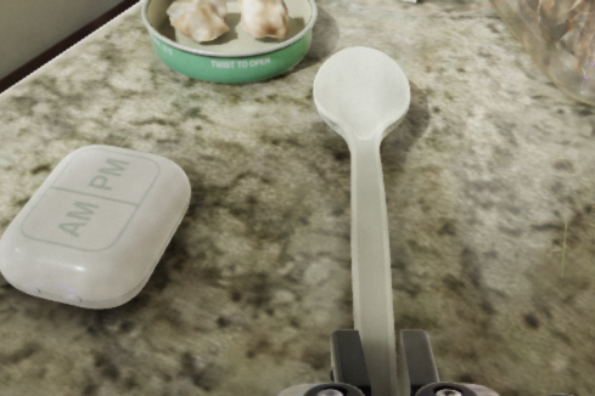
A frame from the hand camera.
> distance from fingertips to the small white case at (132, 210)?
Around 8.6cm.
